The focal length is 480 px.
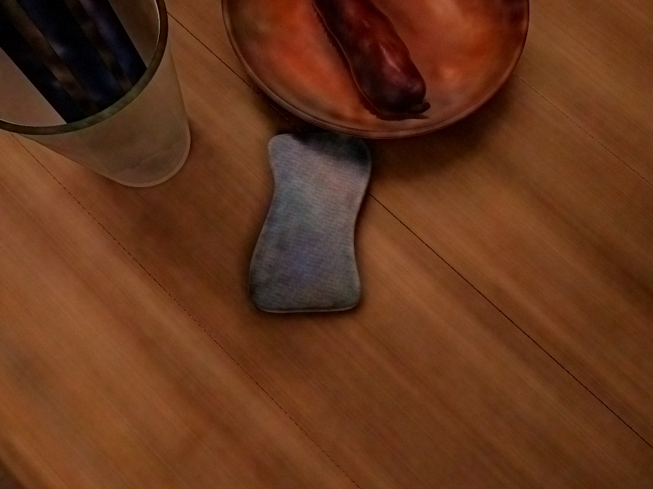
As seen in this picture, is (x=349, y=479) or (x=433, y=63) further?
(x=433, y=63)

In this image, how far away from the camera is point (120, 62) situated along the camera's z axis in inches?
10.51

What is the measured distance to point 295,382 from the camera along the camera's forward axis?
12.25 inches

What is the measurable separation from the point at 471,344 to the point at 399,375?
5.3cm

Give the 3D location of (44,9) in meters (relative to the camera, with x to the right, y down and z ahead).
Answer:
(-0.135, -0.113, 0.229)

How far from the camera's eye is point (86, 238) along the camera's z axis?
1.073ft

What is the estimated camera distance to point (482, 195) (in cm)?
34.4

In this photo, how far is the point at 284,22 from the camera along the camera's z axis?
13.96 inches

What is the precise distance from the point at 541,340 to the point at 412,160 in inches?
6.03

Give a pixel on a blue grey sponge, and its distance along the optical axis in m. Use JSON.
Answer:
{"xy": [303, 231], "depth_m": 0.314}

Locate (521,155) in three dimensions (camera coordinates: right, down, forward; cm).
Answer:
(14.3, -6.5, 35.2)

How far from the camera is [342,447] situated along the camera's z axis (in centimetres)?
30.4

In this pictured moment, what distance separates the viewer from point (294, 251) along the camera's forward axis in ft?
1.018

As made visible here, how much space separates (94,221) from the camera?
1.082 ft

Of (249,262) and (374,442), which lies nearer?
(374,442)

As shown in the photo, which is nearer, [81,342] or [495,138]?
[81,342]

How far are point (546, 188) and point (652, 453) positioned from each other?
0.187 meters

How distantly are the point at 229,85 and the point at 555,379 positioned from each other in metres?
0.308
